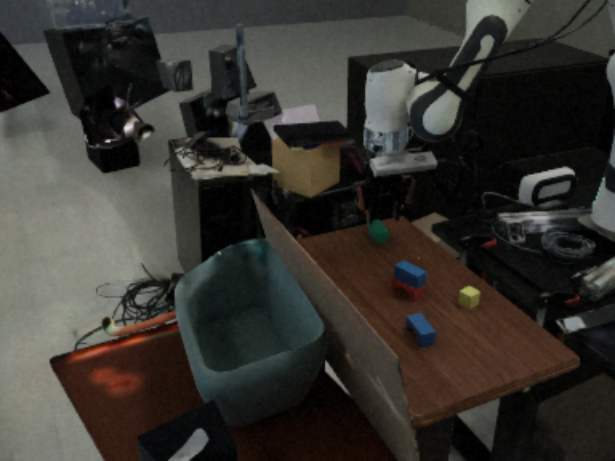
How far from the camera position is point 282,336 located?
1414 mm

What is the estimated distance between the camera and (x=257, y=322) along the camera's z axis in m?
1.481

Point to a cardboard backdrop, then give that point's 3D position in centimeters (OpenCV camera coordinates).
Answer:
[365,362], at (9.3, 21.1, 107.5)

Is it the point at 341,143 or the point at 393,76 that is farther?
the point at 341,143

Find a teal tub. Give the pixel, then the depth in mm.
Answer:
(260, 319), 1491 mm

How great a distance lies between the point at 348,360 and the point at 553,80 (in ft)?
7.260

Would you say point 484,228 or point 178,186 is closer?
point 484,228

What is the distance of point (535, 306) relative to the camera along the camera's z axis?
132.0 cm

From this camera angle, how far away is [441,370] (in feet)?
3.694

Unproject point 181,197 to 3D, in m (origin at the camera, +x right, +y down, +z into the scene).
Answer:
(-0.479, -0.125, 2.602)

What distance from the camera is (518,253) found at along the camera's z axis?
1526 mm

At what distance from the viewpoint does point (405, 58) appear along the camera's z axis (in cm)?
303.7

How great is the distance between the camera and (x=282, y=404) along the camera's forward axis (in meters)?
1.210

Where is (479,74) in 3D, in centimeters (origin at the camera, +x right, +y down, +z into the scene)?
(32.1, -29.1, 124.4)

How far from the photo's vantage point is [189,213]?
2.518 metres

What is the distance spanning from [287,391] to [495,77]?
205.0 cm

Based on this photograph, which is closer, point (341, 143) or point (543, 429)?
point (543, 429)

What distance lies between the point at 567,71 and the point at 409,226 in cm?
178.6

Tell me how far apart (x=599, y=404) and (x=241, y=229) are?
1.316m
